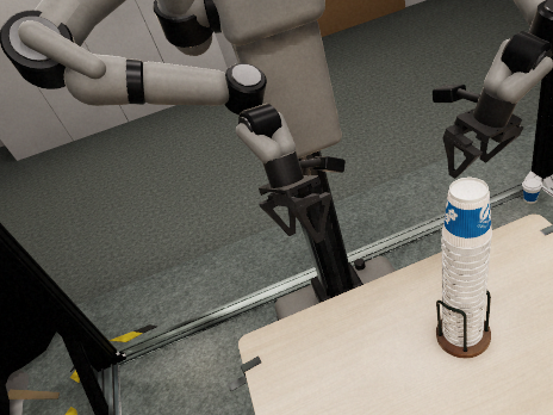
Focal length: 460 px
Tell me the distance between the camera and the black wire cup holder located at 473,351. Reply in plain English.
Close to 829 mm.
Compare the depth of the point at 120,390 and the point at 541,357; which is closer to the camera? Reply in plain English.
Going with the point at 541,357.
Find the distance between the point at 416,400 and the camera. Reply in plain English.
It's 803 mm away.
Estimate the distance from the camera to the point at 258,410. Reply in plain English.
Approximately 887 mm.
What's the distance to the point at 167,366 from the camera position? Reply in plain English.
About 1844 mm from the camera.
Distance of the point at 258,410 relative to the black wire cup holder located at 473,351? Reply in plain English.
Around 441 mm.
Depth estimate for the point at 256,13, please. Reply in plain English.
It's about 837 mm away.
